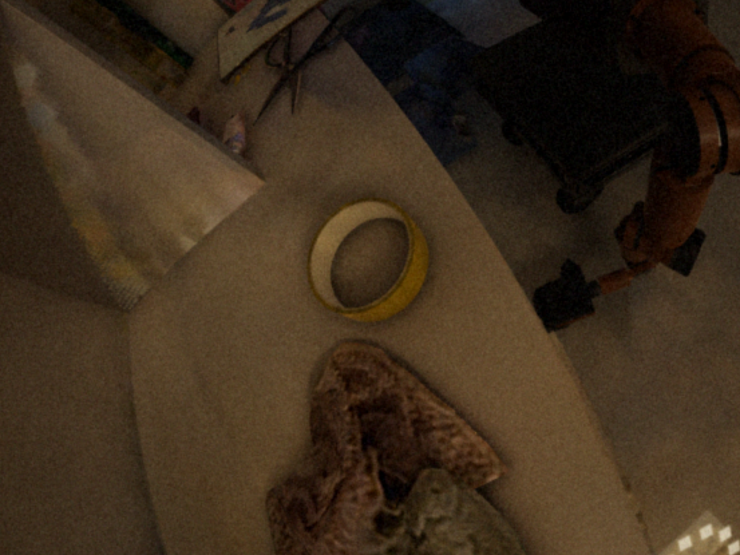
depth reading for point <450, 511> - 0.162 m
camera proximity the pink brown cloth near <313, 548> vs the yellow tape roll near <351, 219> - the pink brown cloth
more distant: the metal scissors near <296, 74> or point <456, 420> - the metal scissors near <296, 74>
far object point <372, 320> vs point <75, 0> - point <75, 0>
